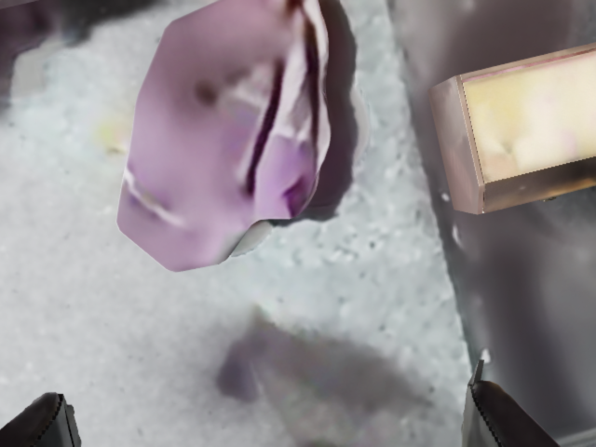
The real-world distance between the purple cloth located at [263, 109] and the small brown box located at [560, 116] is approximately 211 mm.
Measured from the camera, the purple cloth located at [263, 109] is 473 mm away.
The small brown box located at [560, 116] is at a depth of 478 mm.
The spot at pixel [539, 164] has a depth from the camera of 480 mm.
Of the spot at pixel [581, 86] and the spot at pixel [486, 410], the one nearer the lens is the spot at pixel [486, 410].
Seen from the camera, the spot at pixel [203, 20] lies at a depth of 491 mm.
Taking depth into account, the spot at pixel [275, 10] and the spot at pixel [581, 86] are 224 mm apart.
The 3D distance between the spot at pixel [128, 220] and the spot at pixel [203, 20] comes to 157 mm.
